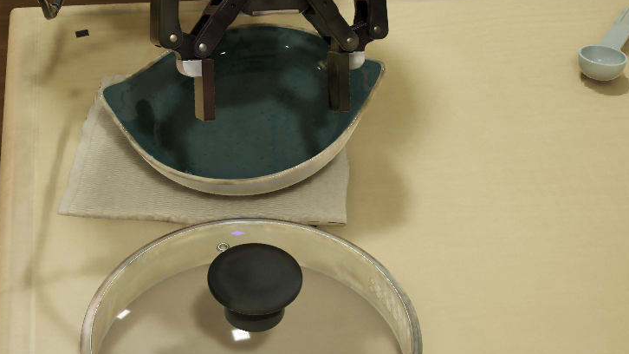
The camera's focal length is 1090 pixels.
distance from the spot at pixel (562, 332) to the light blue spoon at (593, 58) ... 33.3 cm
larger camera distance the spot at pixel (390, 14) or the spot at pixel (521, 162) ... The spot at pixel (390, 14)
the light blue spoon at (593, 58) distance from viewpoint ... 96.8 cm
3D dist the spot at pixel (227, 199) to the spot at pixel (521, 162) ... 23.8 cm
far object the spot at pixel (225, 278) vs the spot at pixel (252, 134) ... The spot at pixel (252, 134)
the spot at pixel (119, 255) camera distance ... 75.3 cm
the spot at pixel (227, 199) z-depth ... 78.9 cm
